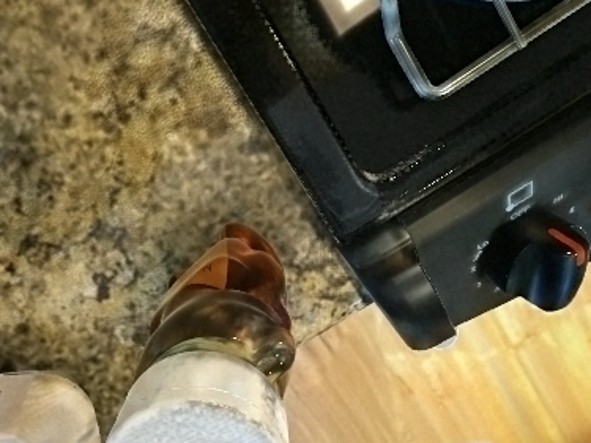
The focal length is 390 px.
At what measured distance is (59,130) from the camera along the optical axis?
19.4 cm

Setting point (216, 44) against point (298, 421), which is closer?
point (216, 44)

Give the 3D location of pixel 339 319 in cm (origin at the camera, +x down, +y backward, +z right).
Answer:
(5.9, -22.9, 2.5)

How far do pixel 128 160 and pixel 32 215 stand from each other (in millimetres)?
63

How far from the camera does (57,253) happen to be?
0.664 ft

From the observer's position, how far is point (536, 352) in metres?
1.258

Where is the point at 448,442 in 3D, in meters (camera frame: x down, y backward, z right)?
(0.722, -1.272, 0.488)

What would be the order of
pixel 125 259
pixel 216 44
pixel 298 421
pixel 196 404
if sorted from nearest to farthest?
pixel 196 404
pixel 216 44
pixel 125 259
pixel 298 421

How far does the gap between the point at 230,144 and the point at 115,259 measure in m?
0.092

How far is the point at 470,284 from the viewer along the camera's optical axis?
246mm

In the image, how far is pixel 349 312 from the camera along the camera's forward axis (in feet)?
0.752

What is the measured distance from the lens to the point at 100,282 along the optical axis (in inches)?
8.18

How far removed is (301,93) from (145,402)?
157mm

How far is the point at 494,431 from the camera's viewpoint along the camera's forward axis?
128.4 centimetres

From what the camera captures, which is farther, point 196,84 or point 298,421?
point 298,421

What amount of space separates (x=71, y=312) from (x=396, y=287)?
0.185 metres

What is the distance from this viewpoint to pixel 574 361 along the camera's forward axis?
127.7 centimetres
